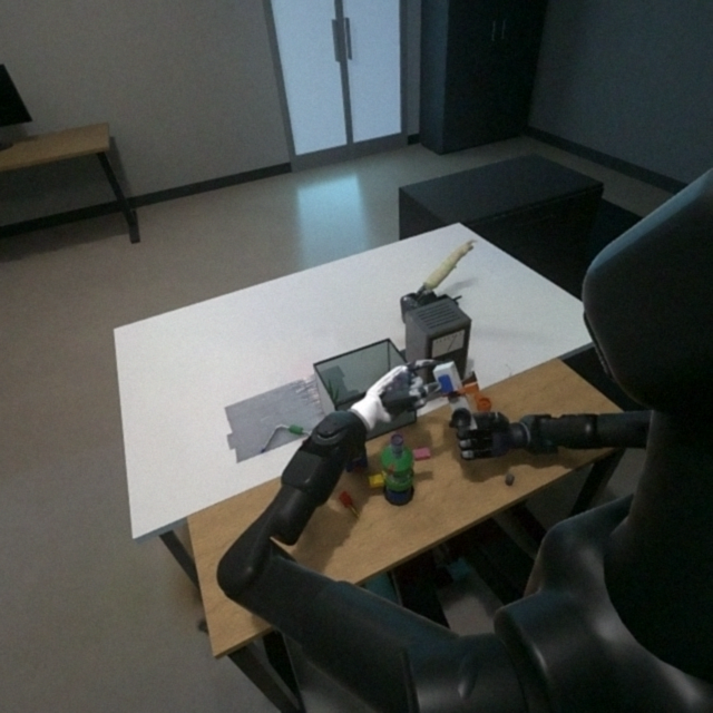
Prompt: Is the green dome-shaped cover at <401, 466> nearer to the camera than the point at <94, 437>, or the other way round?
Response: green dome-shaped cover at <401, 466>

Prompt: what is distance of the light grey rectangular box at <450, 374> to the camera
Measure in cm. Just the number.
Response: 76.9

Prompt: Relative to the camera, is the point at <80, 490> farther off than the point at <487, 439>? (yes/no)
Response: yes

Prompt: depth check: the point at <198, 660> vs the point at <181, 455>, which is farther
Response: point at <198, 660>

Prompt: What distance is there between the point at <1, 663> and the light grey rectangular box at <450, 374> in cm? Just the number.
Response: 174.9

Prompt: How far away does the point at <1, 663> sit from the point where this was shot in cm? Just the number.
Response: 144.4

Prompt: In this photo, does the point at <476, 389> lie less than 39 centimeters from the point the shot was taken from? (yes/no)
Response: no

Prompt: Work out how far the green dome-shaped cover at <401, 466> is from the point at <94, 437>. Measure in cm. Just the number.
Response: 184.1

